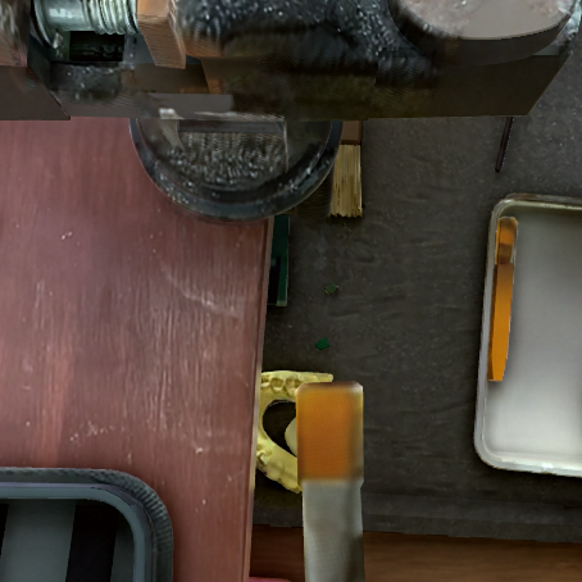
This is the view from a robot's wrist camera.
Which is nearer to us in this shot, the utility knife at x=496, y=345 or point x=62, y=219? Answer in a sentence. Between the utility knife at x=496, y=345 and point x=62, y=219, the lens is nearest to point x=62, y=219.
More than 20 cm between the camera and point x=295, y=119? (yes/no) no
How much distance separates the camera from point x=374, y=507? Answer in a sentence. Looking through the camera, point x=374, y=507 is about 34.2 cm away.
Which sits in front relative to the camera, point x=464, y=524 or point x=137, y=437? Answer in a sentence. Between point x=464, y=524 and point x=137, y=437, the one that comes first in depth is point x=137, y=437.
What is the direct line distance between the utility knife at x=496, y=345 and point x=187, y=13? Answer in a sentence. Taking depth into account, the utility knife at x=496, y=345 and point x=187, y=13 are 27.8 cm apart.
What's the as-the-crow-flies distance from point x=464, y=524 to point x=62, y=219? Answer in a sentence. The vector from point x=464, y=524 to point x=62, y=219 has a length of 24.6 cm.
